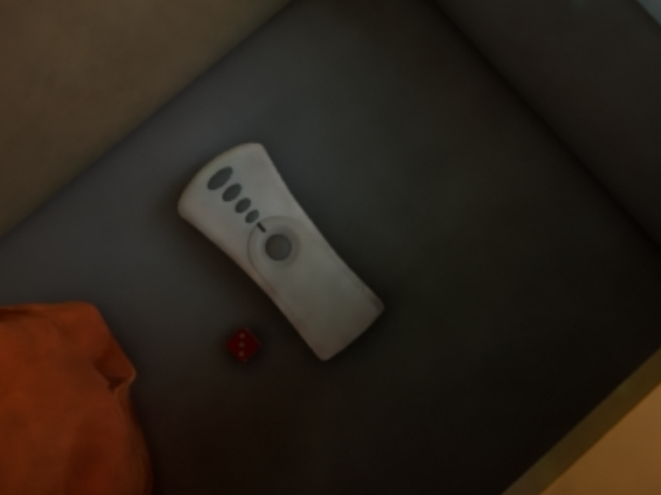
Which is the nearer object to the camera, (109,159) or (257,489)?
(257,489)

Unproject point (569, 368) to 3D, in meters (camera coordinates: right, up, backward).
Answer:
(0.143, -0.072, -0.421)

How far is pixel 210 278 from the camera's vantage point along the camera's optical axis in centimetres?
43.7

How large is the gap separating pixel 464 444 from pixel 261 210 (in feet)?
0.593

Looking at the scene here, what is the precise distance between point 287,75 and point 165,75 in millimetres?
75

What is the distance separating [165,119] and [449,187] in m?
0.180

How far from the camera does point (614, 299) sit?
426 mm

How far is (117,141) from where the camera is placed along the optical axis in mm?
449

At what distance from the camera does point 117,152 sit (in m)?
0.449

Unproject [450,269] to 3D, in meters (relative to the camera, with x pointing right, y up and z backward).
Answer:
(0.073, -0.014, -0.432)

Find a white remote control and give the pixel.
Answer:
(248, 212)

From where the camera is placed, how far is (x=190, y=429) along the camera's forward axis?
1.398 ft

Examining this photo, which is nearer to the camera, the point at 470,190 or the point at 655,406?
the point at 655,406

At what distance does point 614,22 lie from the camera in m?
0.311

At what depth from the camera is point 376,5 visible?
45.5cm

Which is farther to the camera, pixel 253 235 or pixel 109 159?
pixel 109 159

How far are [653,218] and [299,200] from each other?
0.210m

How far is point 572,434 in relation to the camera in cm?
21.6
